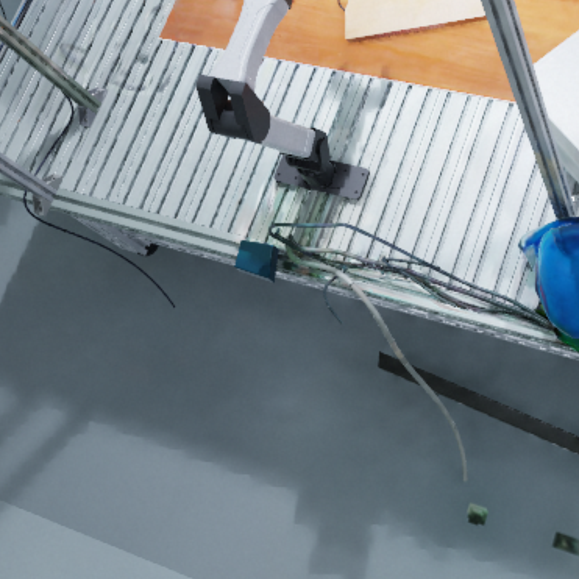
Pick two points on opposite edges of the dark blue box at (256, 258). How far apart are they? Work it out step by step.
Physical size ~ 8.5 cm
Opposite edges: (237, 254), (277, 264)
Size in pixels = sqrt((277 - 237)**2 + (264 - 254)**2) = 41 px
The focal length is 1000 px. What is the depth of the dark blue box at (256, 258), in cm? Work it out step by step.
Distance from the camera = focal length * physical size / size in pixels = 1000 * 8.5 / 41 = 207.3 cm
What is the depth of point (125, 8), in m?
2.40
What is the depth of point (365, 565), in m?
2.50
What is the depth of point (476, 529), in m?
2.47
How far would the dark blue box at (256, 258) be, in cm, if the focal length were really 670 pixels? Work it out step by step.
Distance from the camera = focal length * physical size / size in pixels = 670 * 8.5 / 41 = 138.9 cm
